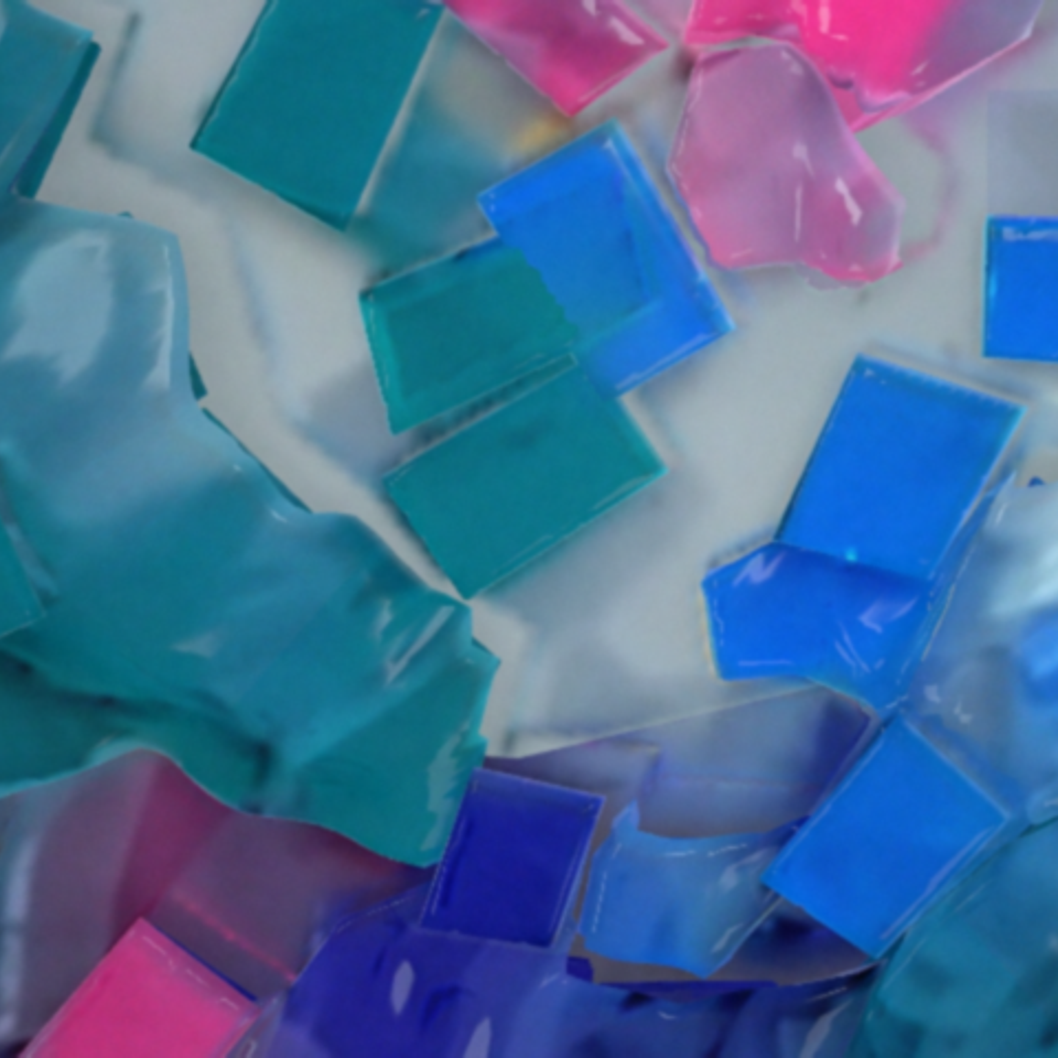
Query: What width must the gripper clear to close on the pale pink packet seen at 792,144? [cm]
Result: About 5.0 cm.
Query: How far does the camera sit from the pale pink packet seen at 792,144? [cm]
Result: Roughly 40.5 cm.
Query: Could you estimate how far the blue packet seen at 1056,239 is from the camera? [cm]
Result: Its depth is about 42.2 cm.
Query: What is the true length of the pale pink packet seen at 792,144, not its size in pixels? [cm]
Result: It comes to about 7.3 cm.
